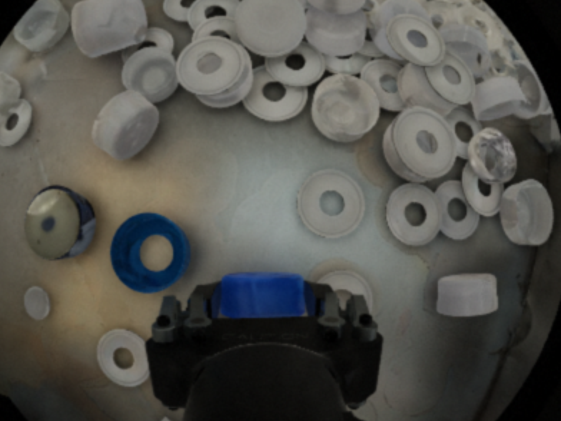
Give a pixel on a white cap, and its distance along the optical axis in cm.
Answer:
[125, 132], 22.5 cm

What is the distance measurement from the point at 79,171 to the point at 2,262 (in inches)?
4.93

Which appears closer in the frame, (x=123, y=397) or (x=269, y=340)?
(x=269, y=340)

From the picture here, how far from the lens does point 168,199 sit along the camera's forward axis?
26.5cm

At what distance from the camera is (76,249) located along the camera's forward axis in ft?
0.768

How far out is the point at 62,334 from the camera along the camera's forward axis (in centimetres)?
24.2

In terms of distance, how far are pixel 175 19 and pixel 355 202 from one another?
0.791 feet

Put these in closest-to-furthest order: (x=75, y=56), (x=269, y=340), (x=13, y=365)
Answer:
(x=269, y=340) → (x=13, y=365) → (x=75, y=56)

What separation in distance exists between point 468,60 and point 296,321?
12.51 inches

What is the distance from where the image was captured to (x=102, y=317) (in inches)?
9.75

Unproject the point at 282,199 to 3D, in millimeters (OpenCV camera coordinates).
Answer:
(2, -9, 270)

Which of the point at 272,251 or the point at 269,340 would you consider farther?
the point at 272,251

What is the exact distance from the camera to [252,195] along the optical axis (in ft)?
0.883

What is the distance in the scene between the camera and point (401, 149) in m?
0.247

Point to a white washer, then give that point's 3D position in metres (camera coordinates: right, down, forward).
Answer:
(427, 118), at (0.120, -0.077, 0.253)

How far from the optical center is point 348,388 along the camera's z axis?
4.09 inches

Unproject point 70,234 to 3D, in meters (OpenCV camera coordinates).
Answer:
(-0.161, 0.015, 0.225)

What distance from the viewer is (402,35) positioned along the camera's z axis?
0.252 meters

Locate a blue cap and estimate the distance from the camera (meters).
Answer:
(135, 269), 0.253 meters

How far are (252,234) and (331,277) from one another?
7.1cm
